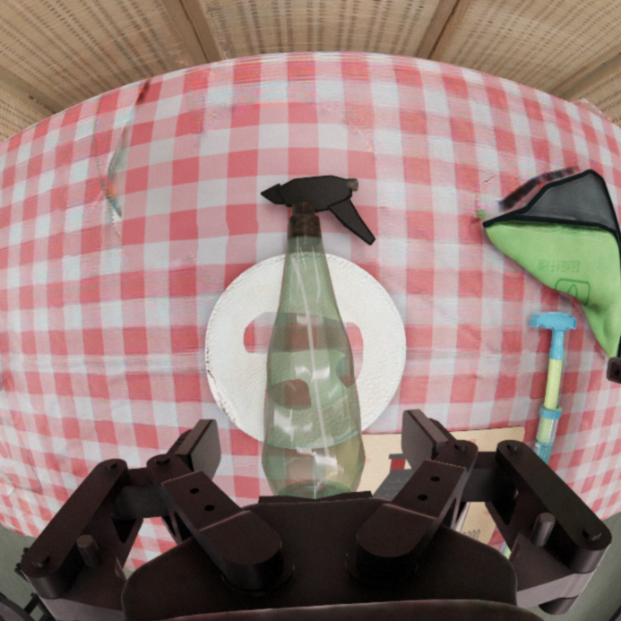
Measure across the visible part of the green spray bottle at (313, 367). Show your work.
Physical span ≈ 7.3 cm
Endpoints: (266, 367), (353, 367)
Span in the image = 353 − 266 = 87 px
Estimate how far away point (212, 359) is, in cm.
32.5
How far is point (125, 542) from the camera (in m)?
0.080
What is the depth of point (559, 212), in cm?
28.1
